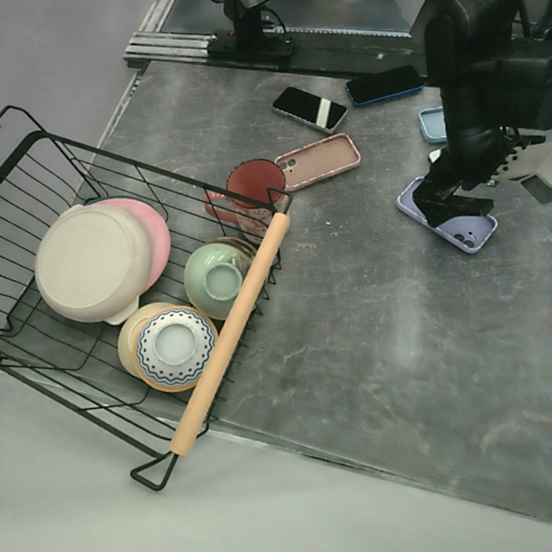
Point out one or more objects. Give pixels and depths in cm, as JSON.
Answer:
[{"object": "black phone", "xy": [301, 109], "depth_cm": 65.1}, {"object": "pink phone case", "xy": [327, 153], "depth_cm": 61.1}, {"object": "cream white bowl", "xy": [103, 259], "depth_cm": 49.2}, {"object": "pink bowl", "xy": [149, 220], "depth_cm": 54.0}, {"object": "black wire basket", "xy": [254, 285], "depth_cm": 32.0}]

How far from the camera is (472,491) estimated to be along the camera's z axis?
0.405 m

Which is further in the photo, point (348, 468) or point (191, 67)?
point (191, 67)

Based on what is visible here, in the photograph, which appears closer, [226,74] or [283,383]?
[283,383]

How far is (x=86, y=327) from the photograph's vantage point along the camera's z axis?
0.535 metres

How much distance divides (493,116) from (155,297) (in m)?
0.517

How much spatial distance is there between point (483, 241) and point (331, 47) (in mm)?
541

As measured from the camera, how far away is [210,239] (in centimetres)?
57.4

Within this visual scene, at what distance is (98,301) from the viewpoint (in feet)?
1.571

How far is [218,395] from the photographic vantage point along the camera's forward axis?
0.454 m

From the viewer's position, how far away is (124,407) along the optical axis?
50.8 cm

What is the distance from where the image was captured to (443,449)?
1.390 feet

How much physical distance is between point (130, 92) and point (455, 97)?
0.757 metres

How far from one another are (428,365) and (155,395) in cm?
40.5

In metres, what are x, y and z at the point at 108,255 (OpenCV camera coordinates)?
(-0.257, -0.031, 0.492)

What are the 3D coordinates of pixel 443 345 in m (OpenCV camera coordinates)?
(0.246, 0.102, 0.471)

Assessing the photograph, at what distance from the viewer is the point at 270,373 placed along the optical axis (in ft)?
1.574

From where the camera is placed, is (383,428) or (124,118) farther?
(124,118)
